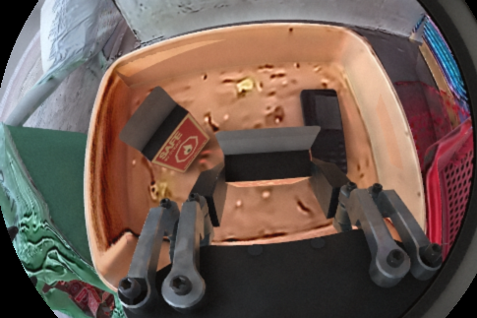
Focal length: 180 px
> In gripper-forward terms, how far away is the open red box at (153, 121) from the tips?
In the pointing direction, the distance still to close between the jaws and the open red box at (153, 121) is 0.014 m.
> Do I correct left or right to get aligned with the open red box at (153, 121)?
Relative to my fingers, the open red box at (153, 121) is on my left.
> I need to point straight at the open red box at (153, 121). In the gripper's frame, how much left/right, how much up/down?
To center the open red box at (153, 121) on the tool axis, the gripper moves 0.100 m left and 0.029 m up.
